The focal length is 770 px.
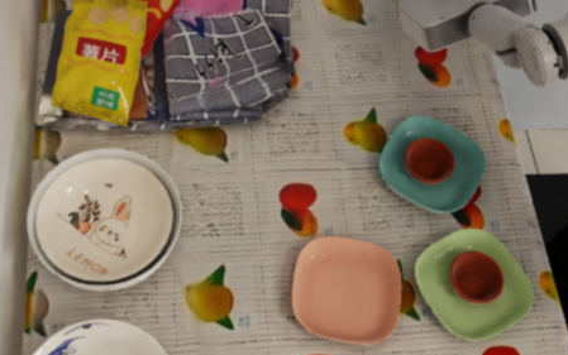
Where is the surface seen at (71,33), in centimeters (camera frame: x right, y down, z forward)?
(-30.4, -20.6, 109.1)

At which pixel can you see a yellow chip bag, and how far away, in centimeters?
[95, 85], 108.9 centimeters

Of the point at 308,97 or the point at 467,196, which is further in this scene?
the point at 308,97

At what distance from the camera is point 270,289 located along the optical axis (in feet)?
3.483

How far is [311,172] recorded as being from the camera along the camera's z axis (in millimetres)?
1155

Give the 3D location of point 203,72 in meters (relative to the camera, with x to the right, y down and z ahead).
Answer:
(-0.123, -0.159, 1.164)

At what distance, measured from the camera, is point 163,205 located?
1.055 meters

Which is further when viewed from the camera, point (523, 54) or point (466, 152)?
point (466, 152)

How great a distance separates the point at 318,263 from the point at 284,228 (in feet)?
0.233

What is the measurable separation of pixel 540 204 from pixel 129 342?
110.1 centimetres

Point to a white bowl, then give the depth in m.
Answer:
(91, 235), 1.055 m

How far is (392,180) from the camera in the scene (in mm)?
1159

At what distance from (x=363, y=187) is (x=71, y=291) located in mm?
442

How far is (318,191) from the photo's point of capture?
3.743 feet

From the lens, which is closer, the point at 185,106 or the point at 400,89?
the point at 185,106

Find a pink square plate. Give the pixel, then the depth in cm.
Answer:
(337, 282), 107.4 cm

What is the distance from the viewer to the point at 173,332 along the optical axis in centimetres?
101.9

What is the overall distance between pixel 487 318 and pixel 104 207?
1.799ft

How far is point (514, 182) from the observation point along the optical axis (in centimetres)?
118.4

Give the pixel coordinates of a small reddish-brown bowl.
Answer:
(487, 283)

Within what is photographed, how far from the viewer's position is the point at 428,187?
1.160 meters
